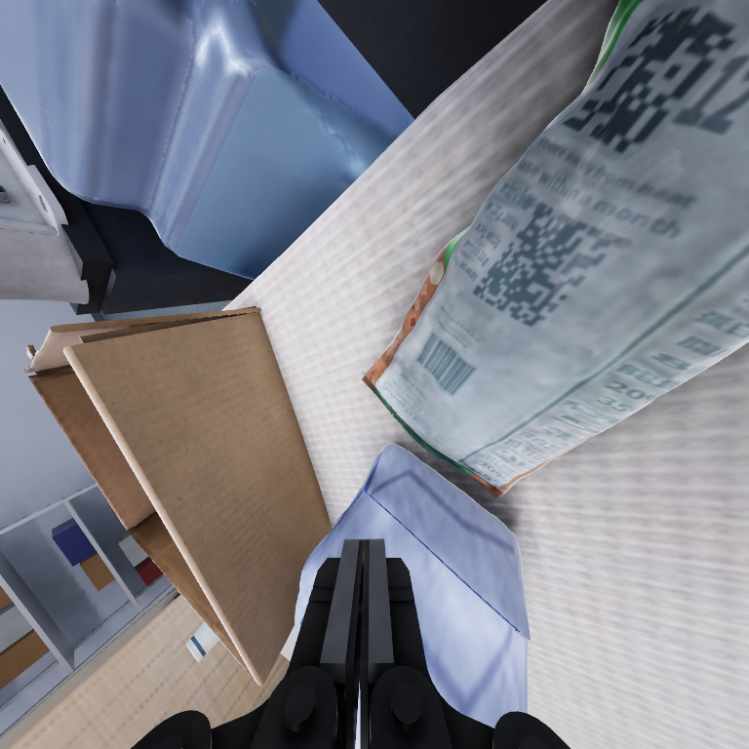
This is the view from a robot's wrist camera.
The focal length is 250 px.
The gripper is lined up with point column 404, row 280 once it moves 19 mm to the right and 112 mm up.
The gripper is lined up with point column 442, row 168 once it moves 31 mm to the right and 150 mm up.
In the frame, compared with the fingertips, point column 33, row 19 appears higher.
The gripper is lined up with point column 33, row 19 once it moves 222 mm to the left and 296 mm up.
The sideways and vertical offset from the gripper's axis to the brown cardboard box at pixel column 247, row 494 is 87 mm to the left and 23 mm down.
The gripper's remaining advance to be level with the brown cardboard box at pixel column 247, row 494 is 95 mm.
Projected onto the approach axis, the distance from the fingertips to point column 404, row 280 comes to 53 mm.
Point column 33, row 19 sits 163 mm from the camera.
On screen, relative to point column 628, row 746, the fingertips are higher.
